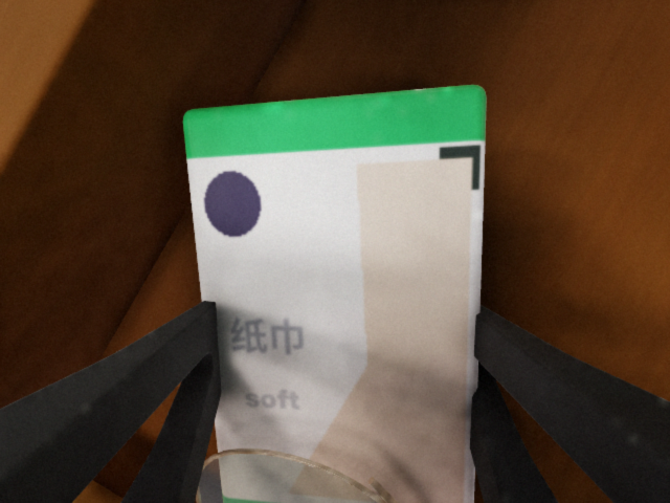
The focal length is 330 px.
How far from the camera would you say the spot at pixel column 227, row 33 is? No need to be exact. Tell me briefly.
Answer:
Roughly 8 centimetres.
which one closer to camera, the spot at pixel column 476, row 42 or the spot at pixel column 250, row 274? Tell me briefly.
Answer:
The spot at pixel column 250, row 274 is nearer.
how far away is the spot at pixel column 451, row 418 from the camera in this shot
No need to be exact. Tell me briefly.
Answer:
The spot at pixel column 451, row 418 sits about 8 centimetres away.
